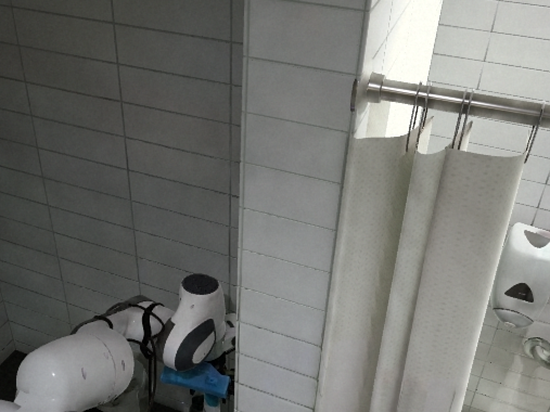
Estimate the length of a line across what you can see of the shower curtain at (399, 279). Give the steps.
Real span ≈ 20.9 cm
Edges: (333, 268), (490, 295)
Apparent span = sqrt((490 - 333)^2 + (295 - 268)^2) = 159 px
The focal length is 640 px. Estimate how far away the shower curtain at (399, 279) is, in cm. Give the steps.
Distance from the camera = focal length * real span / apparent span = 640 * 20.9 / 159 = 84.1 cm
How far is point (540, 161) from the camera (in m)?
1.68
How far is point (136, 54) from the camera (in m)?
1.15
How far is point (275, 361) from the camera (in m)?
1.07
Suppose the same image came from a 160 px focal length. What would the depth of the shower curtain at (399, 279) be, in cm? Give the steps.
Distance from the camera = focal length * real span / apparent span = 160 * 20.9 / 159 = 21.0 cm
